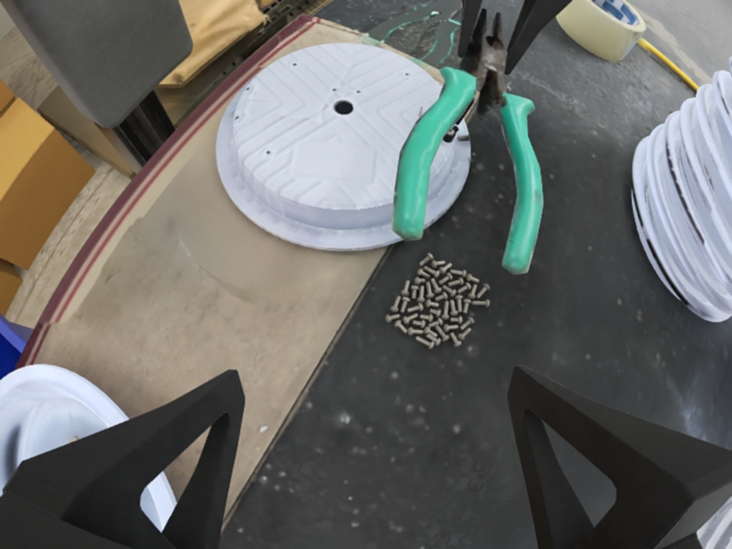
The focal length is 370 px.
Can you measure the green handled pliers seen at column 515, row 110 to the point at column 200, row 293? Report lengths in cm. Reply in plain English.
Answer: I get 19.7cm.
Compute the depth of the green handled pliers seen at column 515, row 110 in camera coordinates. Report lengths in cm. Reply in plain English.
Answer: 15.8cm from the camera.
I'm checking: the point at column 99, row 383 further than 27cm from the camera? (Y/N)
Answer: N.
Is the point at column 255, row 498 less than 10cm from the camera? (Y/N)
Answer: N.
